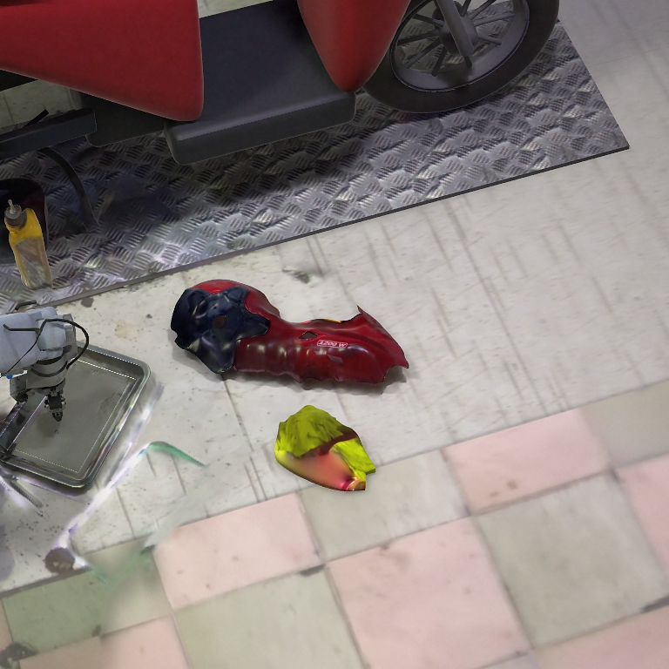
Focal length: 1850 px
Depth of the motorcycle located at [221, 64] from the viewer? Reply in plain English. 3.87 m, roughly.
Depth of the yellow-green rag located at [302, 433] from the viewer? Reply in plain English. 3.64 m, roughly.
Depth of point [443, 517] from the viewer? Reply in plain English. 3.61 m, roughly.
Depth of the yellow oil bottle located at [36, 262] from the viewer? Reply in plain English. 3.83 m, roughly.
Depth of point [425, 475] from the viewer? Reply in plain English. 3.67 m, roughly.
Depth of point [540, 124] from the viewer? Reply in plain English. 4.18 m, roughly.
